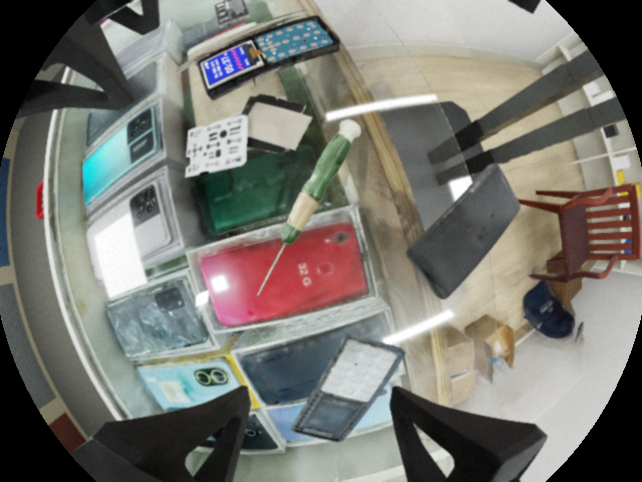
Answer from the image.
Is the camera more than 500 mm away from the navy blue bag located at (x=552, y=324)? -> Yes.
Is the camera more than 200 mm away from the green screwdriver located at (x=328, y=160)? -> No.
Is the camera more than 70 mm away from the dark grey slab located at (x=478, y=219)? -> Yes.
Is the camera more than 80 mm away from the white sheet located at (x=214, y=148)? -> Yes.
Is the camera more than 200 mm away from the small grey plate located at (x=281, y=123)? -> No.
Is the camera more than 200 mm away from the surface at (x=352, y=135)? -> No.
